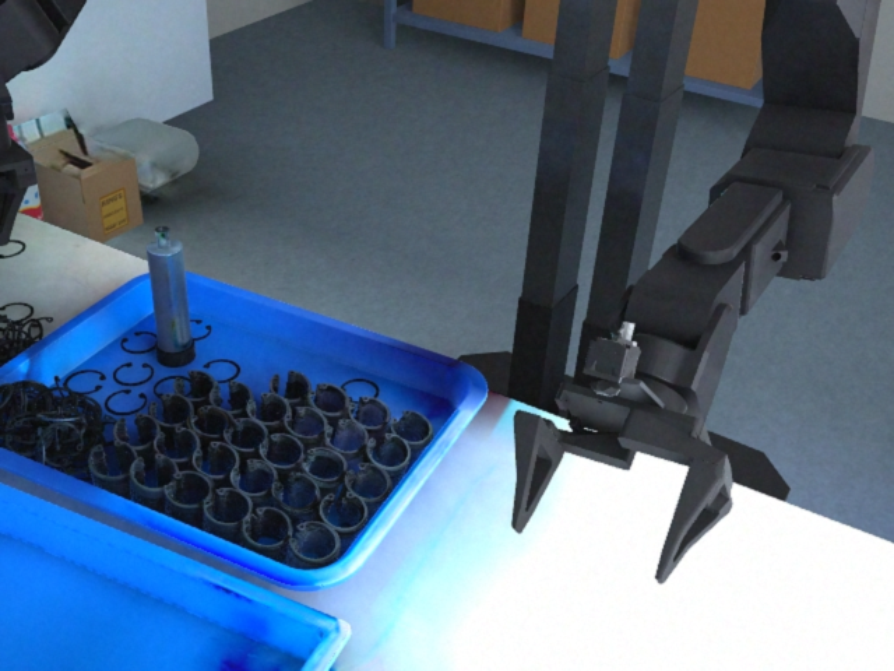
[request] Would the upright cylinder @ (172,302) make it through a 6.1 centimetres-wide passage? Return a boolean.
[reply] True
